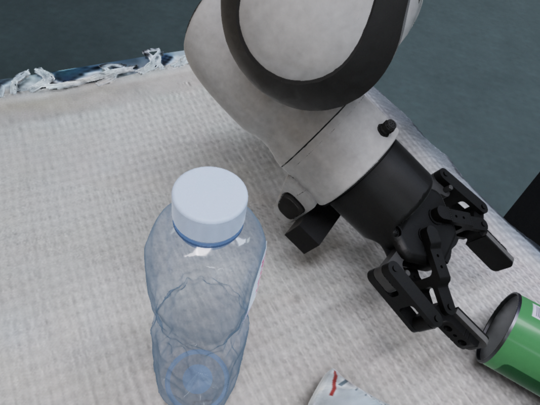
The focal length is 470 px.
Need the closer of the surface at [97, 154] and the surface at [46, 272] to the camera.
The surface at [46, 272]
Is it the case that the surface at [437, 326] is closer to the camera than the surface at [367, 56]? (Y/N)
N
which one is more distant the surface at [146, 382] or the surface at [452, 208]
The surface at [452, 208]
I want to know how far the surface at [326, 311] is from the camera.
43.9 centimeters
What is the Euclidean distance between the surface at [326, 311] and the surface at [367, 56]?
27.0 centimeters
